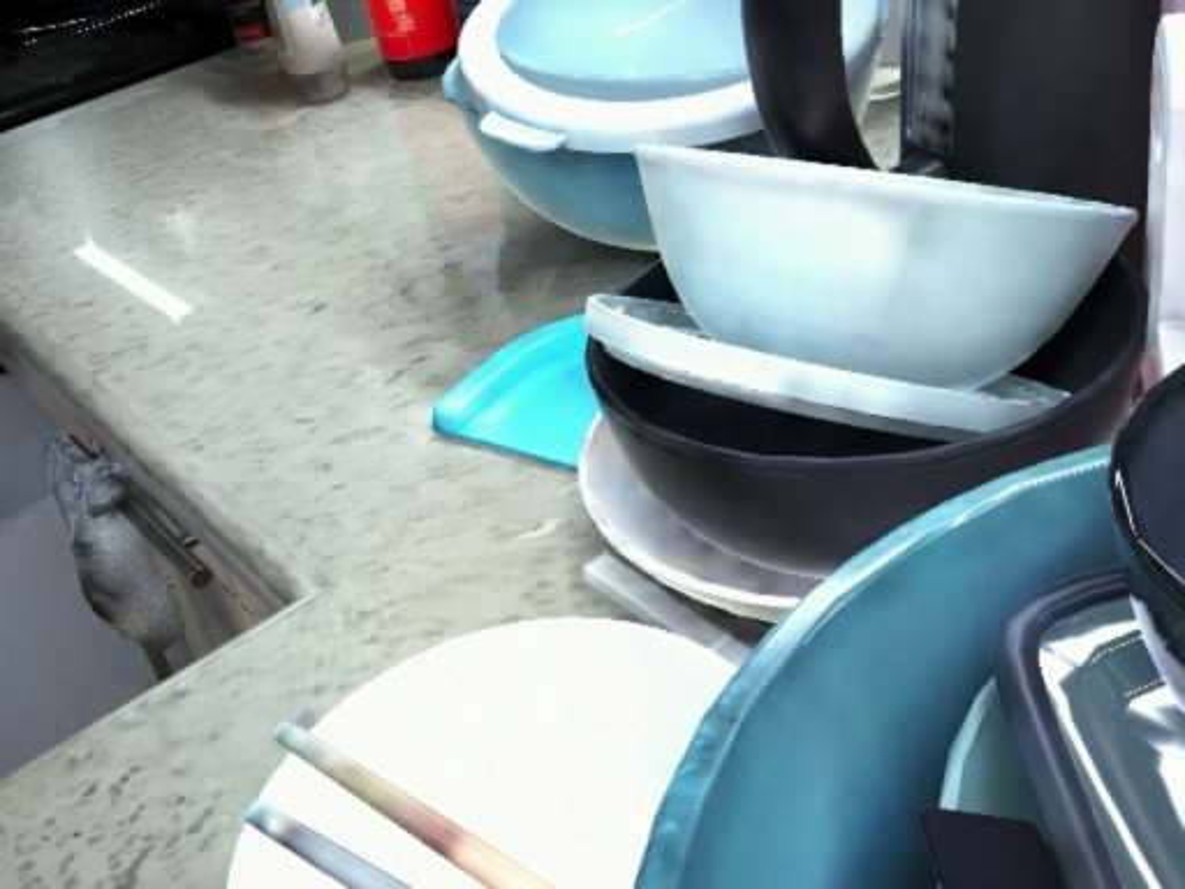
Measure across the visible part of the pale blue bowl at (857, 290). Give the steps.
Actual span ≈ 12.1 cm
Edge pixels: (657, 243), (1078, 303)
Span in pixels = √((1078 - 657)² + (303 - 243)²) = 425 px
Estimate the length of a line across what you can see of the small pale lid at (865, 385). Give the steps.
Actual span ≈ 12.5 cm
Edge pixels: (583, 326), (1024, 419)
Span in pixels = √((1024 - 583)² + (419 - 326)²) = 451 px
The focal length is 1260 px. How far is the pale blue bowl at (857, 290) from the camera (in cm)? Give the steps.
Depth = focal length · actual span / span in pixels = 1260 · 12.1 / 425 = 35.9 cm
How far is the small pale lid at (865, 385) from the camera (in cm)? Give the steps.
Depth = focal length · actual span / span in pixels = 1260 · 12.5 / 451 = 34.9 cm
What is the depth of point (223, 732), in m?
0.40
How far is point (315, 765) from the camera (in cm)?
19.3
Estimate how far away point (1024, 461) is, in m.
0.33
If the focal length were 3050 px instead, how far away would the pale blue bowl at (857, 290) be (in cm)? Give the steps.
Depth = focal length · actual span / span in pixels = 3050 · 12.1 / 425 = 86.8 cm
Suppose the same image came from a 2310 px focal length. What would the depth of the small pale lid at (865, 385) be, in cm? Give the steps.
Depth = focal length · actual span / span in pixels = 2310 · 12.5 / 451 = 64.0 cm
